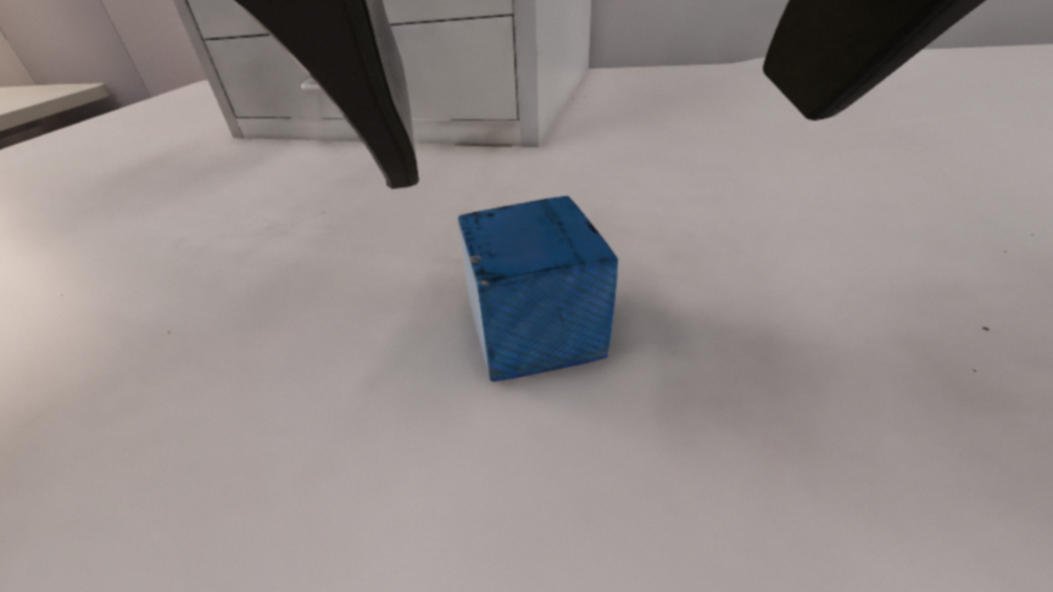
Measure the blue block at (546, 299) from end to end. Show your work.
Real size ≈ 6.9 cm
Endpoints: (528, 201), (560, 368)
Size in the image = √((560 − 528)² + (368 − 201)²) = 170 px
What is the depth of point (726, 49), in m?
0.520
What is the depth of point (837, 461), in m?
0.133
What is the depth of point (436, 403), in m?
0.168
